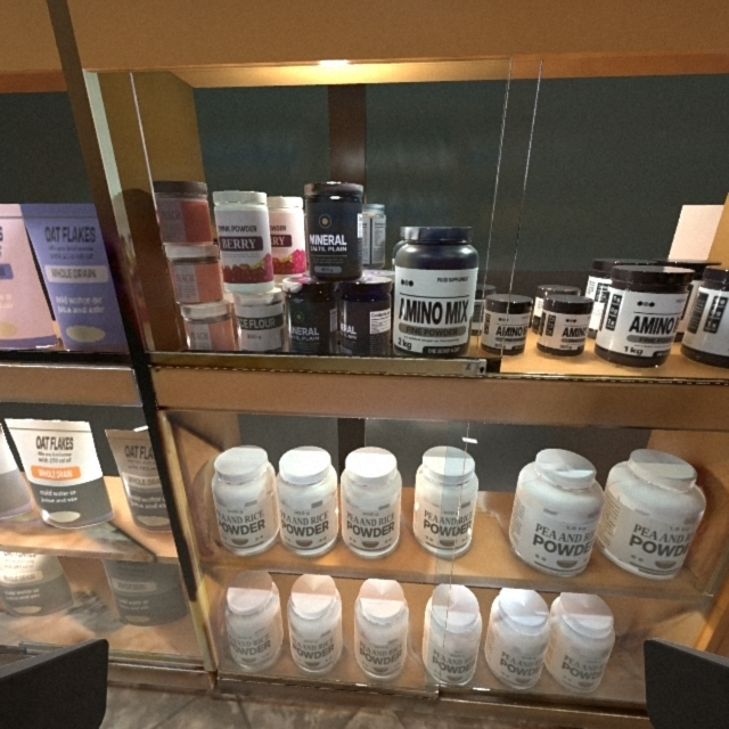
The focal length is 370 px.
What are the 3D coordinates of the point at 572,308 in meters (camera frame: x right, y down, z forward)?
(0.406, -0.110, 0.721)

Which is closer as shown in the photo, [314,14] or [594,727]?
[314,14]

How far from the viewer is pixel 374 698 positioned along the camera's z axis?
1027mm

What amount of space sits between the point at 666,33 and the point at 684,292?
0.38m

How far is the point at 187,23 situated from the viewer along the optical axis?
0.51 m

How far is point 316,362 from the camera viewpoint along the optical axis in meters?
0.68

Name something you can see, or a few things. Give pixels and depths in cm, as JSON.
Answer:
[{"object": "sliding glass door", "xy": [517, 149], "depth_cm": 54.8}, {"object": "small black tub", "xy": [556, 335], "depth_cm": 75.0}, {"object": "large black tub", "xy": [641, 336], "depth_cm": 67.3}]

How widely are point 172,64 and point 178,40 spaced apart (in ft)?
0.10

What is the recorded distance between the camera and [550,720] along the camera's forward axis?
3.281 feet

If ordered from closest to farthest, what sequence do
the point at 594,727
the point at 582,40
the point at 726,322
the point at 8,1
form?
the point at 582,40, the point at 8,1, the point at 726,322, the point at 594,727

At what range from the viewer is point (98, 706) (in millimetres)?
66

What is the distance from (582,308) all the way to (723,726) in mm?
780

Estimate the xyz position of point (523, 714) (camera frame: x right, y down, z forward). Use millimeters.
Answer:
(431, 949, 1001)

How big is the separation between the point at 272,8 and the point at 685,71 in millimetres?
821

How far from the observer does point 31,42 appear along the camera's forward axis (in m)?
0.54

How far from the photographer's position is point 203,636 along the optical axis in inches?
38.70

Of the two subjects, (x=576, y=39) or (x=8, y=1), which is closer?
(x=576, y=39)

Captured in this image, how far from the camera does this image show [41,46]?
1.763ft
